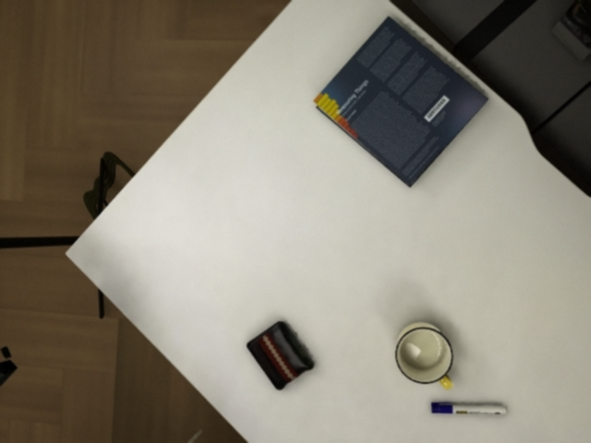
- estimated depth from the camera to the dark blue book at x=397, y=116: 107cm
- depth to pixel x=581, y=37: 122cm
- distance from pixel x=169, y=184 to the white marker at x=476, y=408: 72cm
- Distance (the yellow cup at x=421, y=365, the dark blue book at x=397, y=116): 46cm
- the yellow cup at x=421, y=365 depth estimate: 110cm
